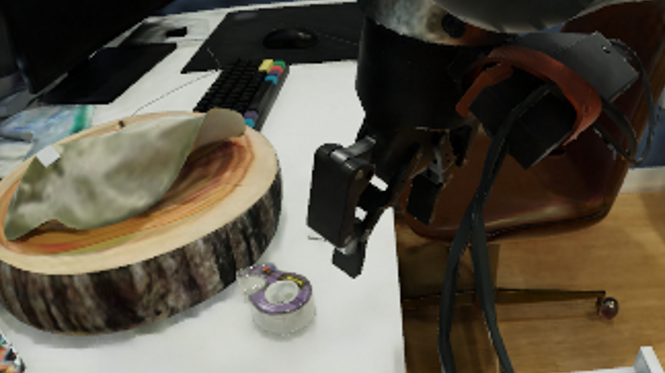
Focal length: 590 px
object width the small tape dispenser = 54 mm
